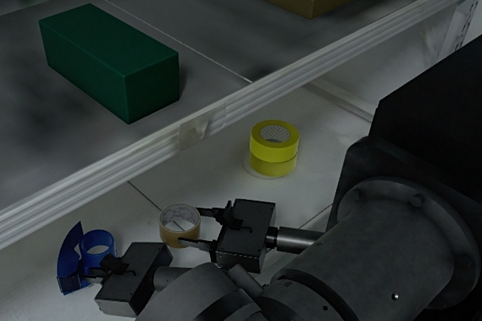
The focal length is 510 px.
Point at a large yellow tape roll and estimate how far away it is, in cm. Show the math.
Location: (267, 154)
Opposite edges: (250, 139), (297, 143)
Size in pixels = sqrt((297 - 250)^2 + (143 - 139)^2) = 47 px
True size ≈ 12.1 cm
Distance from the camera = focal length * true size / size in pixels = 510 * 12.1 / 47 = 131.3 cm
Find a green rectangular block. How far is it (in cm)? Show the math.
Location: (90, 47)
Opposite edges: (85, 92), (133, 27)
Size in pixels = sqrt((133 - 85)^2 + (92 - 27)^2) = 81 px
True size ≈ 11.8 cm
Distance from the camera = focal length * true size / size in pixels = 510 * 11.8 / 81 = 74.3 cm
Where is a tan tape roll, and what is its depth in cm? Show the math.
Location: (177, 208)
Opposite edges: (179, 202), (179, 248)
Size in pixels = 248 - 202 = 46 px
True size ≈ 9.7 cm
Distance from the camera = focal length * true size / size in pixels = 510 * 9.7 / 46 = 107.5 cm
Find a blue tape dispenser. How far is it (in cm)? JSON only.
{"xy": [70, 260], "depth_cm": 103.9}
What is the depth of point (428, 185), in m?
0.438
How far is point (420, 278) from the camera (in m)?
0.415
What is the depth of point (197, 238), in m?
1.049
